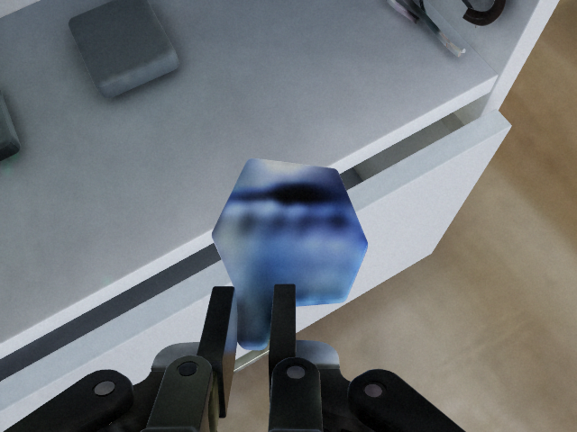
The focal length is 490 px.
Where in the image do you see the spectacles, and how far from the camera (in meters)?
(457,32), 0.321 meters

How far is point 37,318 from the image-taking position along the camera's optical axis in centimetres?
27.8

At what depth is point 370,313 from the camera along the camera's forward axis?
66.5 cm

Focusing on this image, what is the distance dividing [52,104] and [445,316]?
1.750 ft

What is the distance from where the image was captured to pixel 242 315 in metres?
0.166

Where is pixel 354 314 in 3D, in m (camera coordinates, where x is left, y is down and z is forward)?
(-0.090, 0.133, 0.666)

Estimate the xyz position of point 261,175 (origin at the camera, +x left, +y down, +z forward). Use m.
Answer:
(0.010, -0.015, 0.189)

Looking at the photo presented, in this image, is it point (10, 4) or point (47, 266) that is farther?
point (47, 266)

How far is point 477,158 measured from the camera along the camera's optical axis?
1.167 ft

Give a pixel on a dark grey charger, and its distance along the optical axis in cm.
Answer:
(123, 59), 32.6 cm

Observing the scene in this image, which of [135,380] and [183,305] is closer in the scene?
[183,305]

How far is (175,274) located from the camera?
0.573 metres

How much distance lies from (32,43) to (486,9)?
0.313 meters

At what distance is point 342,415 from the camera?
0.115m

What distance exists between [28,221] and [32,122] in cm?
7.4

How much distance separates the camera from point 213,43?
34.8 centimetres

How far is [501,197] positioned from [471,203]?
45 millimetres

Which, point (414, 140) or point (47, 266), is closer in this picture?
point (47, 266)

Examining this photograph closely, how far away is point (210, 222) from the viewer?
0.294 metres
